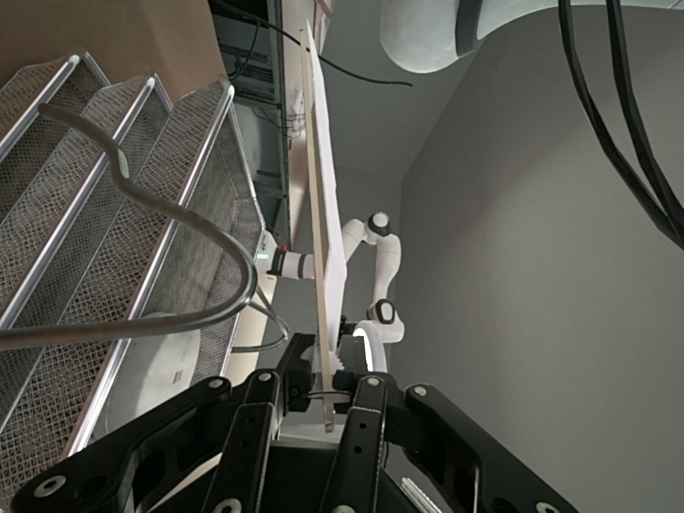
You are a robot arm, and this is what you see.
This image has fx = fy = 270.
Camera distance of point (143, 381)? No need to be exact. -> 0.21 metres
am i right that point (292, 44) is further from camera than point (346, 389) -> yes
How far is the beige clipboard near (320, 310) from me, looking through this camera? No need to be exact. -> 0.14 metres
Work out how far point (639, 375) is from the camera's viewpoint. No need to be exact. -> 1.32 metres
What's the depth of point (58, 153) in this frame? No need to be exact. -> 0.20 metres
